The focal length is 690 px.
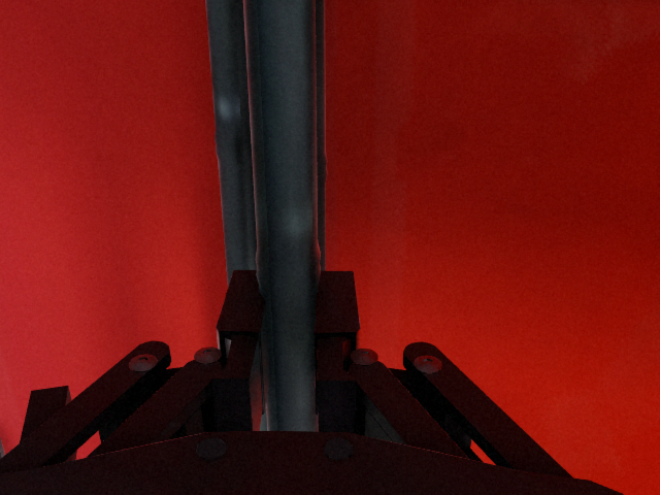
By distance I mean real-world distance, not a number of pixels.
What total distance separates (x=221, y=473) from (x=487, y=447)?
0.04 meters

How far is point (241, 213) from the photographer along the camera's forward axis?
6.78 inches

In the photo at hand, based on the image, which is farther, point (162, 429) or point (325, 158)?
point (325, 158)

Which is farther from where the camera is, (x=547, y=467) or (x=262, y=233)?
(x=262, y=233)

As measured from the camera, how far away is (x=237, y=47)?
153mm

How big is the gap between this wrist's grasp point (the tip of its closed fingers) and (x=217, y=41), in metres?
0.06

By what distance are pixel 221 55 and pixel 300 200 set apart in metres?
0.06

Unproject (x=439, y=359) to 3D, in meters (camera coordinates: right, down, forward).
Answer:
(0.018, 0.018, 0.110)

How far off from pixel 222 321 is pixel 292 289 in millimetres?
13

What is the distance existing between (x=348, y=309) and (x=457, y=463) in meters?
0.04

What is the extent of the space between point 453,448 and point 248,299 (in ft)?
0.16

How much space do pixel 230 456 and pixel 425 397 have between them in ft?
0.12

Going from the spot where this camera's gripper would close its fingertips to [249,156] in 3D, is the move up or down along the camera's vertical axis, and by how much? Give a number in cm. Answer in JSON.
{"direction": "up", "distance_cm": 3.4}

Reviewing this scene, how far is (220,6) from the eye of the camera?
14.9 centimetres

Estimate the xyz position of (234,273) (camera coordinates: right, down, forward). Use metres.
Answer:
(-0.018, 0.005, 0.132)

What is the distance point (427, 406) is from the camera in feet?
0.36

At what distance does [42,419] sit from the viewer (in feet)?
0.33

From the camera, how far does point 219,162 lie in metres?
0.17

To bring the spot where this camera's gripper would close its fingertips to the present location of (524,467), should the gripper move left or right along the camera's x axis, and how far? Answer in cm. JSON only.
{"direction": "right", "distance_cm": 3.2}

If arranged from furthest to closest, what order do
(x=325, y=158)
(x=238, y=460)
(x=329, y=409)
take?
(x=325, y=158), (x=329, y=409), (x=238, y=460)

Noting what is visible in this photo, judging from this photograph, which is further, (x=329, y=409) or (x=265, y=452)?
(x=329, y=409)

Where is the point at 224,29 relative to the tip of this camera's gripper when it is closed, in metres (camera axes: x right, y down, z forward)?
(-0.016, -0.060, 0.013)

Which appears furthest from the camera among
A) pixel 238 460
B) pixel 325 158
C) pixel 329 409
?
pixel 325 158

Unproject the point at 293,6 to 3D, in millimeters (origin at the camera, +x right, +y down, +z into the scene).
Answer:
(-5, -35, 99)

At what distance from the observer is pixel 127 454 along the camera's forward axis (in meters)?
0.09

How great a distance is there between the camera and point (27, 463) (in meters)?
0.09

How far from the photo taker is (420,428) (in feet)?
0.32
